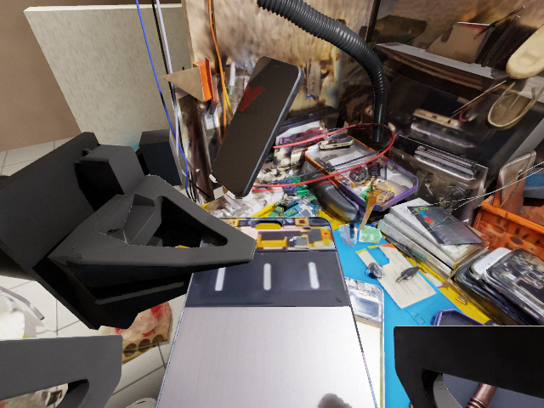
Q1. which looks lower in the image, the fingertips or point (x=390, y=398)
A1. Point (x=390, y=398) is lower in the image.

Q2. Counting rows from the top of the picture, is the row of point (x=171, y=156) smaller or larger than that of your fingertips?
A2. The row number is smaller for point (x=171, y=156).

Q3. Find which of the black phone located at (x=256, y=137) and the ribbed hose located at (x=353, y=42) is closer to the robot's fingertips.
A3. That would be the black phone.

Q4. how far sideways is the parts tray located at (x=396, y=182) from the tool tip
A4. Should be 188 mm right.

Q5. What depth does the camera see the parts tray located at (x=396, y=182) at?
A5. I'd say 368 mm.

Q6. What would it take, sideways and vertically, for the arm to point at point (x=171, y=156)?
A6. Slide 77 mm left and 96 mm up.

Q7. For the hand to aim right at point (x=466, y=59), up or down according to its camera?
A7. Up, in the camera frame.

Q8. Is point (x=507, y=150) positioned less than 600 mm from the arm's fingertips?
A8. Yes.

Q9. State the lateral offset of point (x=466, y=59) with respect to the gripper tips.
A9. Probably 247 mm right.

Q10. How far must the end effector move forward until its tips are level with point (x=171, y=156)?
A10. 115 mm along the approach axis.

